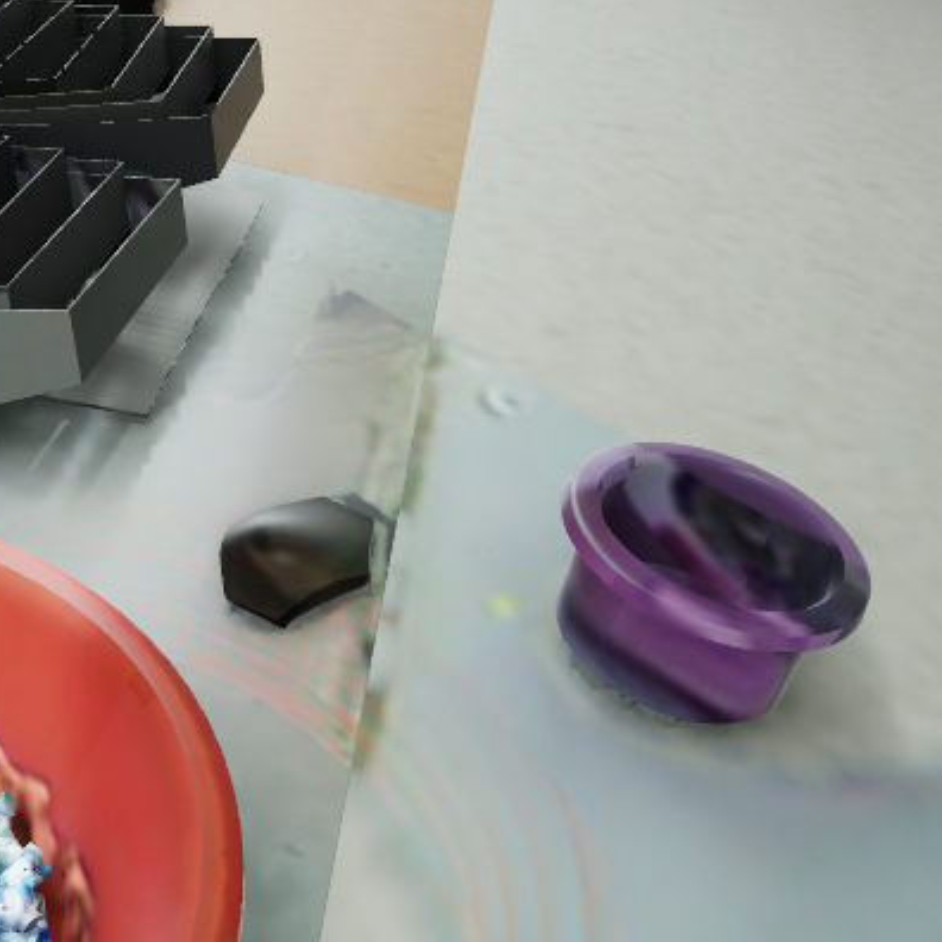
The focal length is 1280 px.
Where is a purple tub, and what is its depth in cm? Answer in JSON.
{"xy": [719, 572], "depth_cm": 51.6}
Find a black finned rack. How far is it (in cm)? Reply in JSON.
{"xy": [89, 60], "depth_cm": 65.9}
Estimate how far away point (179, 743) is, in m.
0.315
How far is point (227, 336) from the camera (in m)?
0.632
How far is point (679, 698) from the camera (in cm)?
44.8
